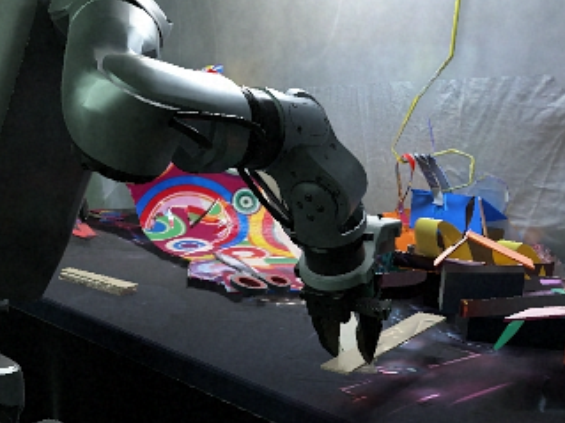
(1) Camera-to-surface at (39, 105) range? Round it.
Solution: Roughly 0.72 m.
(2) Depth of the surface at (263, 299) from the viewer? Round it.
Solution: Roughly 1.13 m.
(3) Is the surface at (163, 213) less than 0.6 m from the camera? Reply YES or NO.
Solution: NO.
